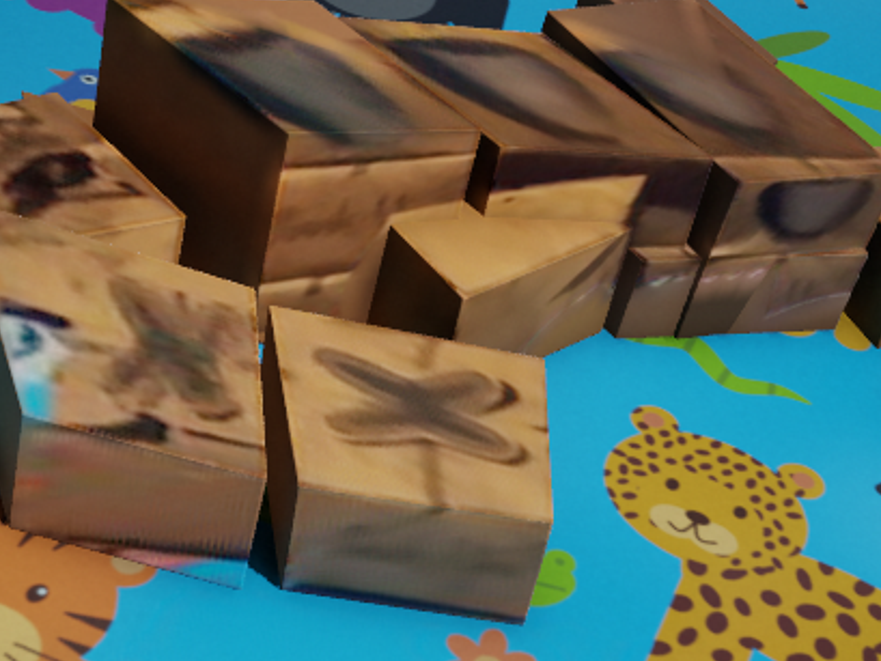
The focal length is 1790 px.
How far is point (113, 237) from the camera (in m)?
0.667
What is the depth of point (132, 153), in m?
0.721
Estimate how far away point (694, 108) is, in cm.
76.1
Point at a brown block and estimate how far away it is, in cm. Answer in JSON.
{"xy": [91, 418], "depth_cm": 57.1}
